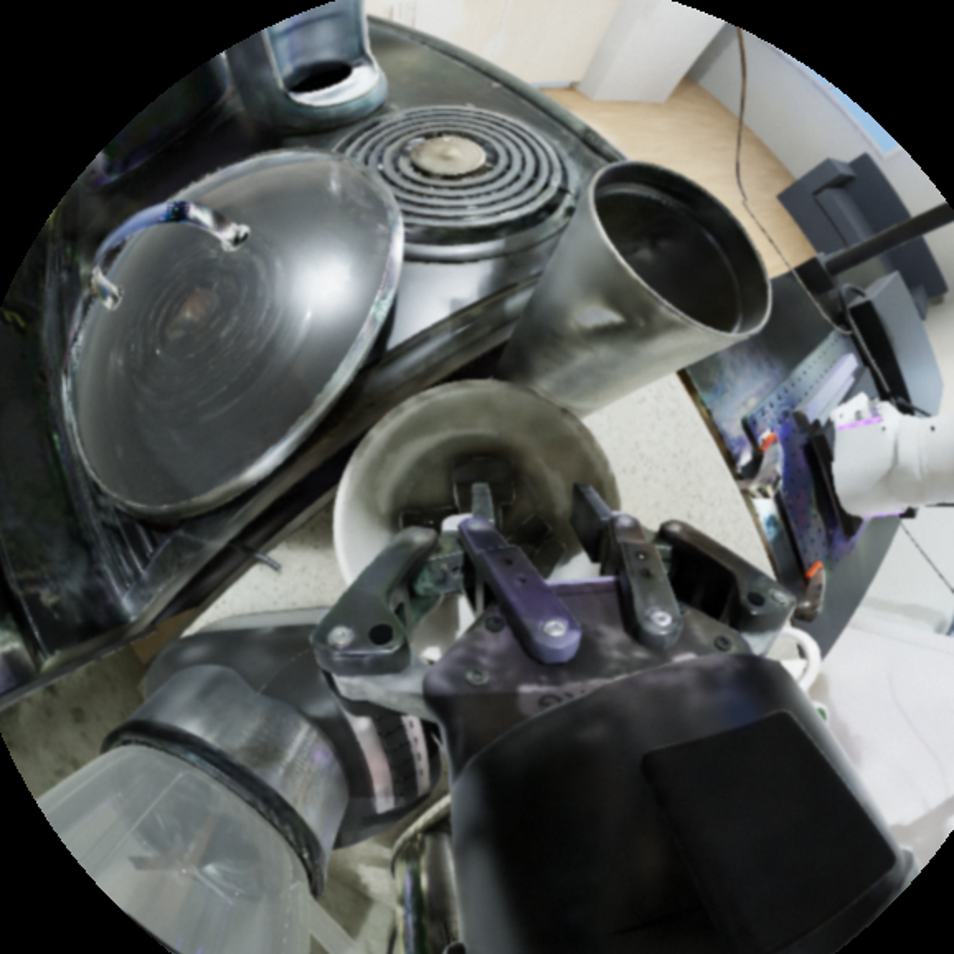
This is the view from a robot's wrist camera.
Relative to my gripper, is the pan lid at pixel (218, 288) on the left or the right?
The pan lid at pixel (218, 288)? left.
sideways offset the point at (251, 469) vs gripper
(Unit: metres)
Just about 0.149 metres to the left.
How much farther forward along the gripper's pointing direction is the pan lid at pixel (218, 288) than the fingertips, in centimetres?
Roughly 5.2 centimetres.
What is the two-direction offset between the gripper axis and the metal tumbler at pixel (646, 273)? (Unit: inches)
Shift 2.6 inches to the right and 4.4 inches up.
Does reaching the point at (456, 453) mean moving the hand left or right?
From what I can see, left.
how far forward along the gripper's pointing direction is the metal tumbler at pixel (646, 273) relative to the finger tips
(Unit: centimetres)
I'd say 3.1 centimetres.
